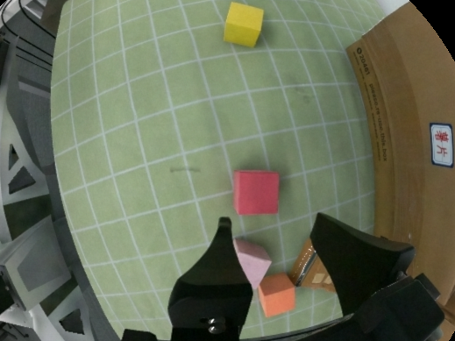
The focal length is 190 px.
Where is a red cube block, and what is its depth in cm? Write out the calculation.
Position in the image: (259, 195)
Opposite edges: (255, 170), (255, 214)
Span in the image = 214 - 170 = 44 px
Real span ≈ 3.7 cm
Depth = focal length · real span / span in the image = 190 · 3.7 / 44 = 16.0 cm
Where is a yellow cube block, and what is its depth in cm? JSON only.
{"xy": [242, 32], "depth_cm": 14.2}
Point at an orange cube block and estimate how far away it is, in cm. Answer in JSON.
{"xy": [276, 291], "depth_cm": 17.5}
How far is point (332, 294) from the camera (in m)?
0.216
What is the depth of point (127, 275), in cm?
20.8
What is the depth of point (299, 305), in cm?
21.8
